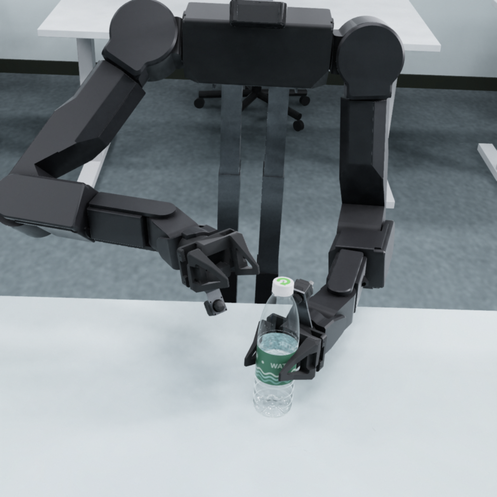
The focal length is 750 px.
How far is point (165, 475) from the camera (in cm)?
107.0
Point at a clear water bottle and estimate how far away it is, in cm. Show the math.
Pixel: (266, 395)
Opposite edges: (256, 352), (291, 356)
Size in the image = √((291 - 256)² + (356 - 352)²) = 35 px
Physical size ≈ 5.6 cm
Distance from the camera = focal length · physical size / size in the image = 750 · 5.6 / 35 = 120.0 cm
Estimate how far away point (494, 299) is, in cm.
269.7
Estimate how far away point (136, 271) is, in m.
2.761
